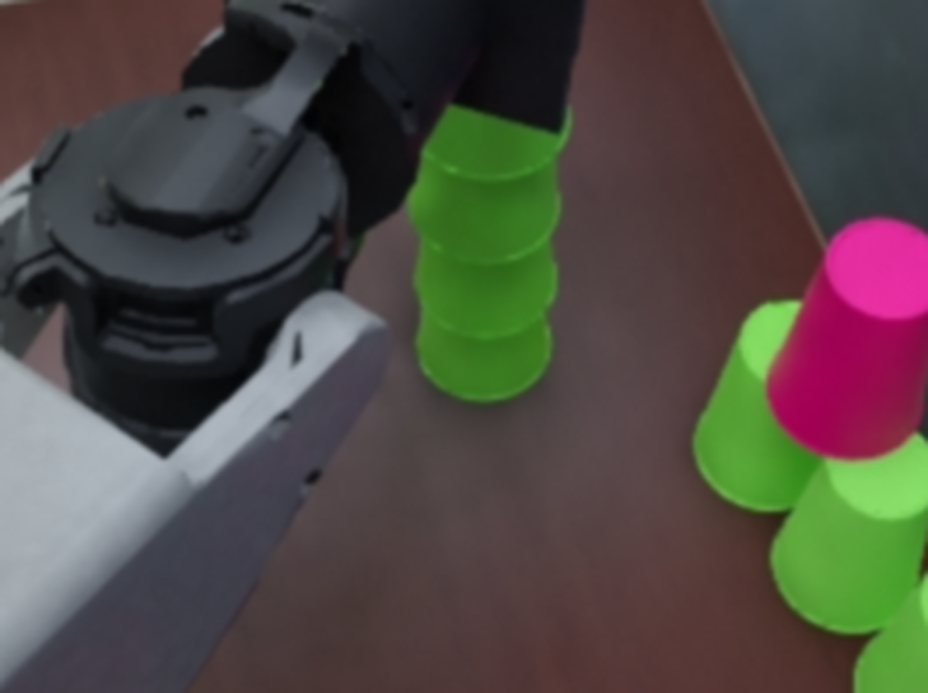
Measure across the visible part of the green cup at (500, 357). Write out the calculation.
Real size ≈ 5.8 cm
Edge pixels: (417, 357), (549, 357)
Apparent size = 549 - 417 = 132 px
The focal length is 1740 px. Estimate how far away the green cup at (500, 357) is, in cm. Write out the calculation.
Distance = focal length · real size / apparent size = 1740 · 5.8 / 132 = 76.5 cm
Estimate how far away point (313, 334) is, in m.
0.36
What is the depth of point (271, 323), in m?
0.36
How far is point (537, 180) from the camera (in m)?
0.65
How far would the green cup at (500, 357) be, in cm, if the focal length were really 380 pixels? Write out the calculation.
Distance = focal length · real size / apparent size = 380 · 5.8 / 132 = 16.7 cm
